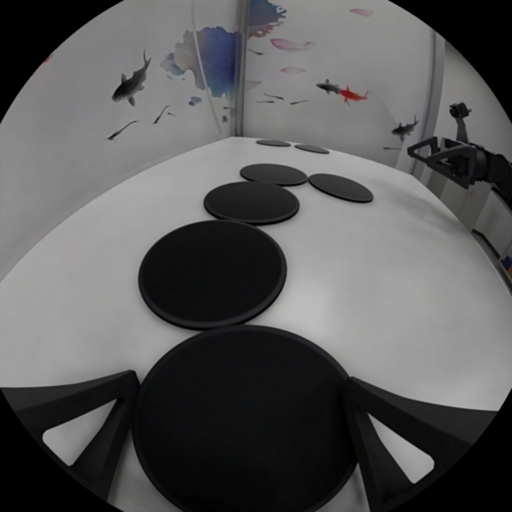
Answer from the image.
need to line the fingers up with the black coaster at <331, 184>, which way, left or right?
right
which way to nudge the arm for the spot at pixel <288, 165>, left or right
right
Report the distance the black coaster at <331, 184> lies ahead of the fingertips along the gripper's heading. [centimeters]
23.0 cm
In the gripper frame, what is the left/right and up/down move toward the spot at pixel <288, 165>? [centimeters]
right: 7.2 cm, then up: 20.4 cm
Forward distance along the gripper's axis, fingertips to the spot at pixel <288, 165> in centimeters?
31.8 cm
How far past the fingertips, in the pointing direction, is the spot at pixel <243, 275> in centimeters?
6.5 cm
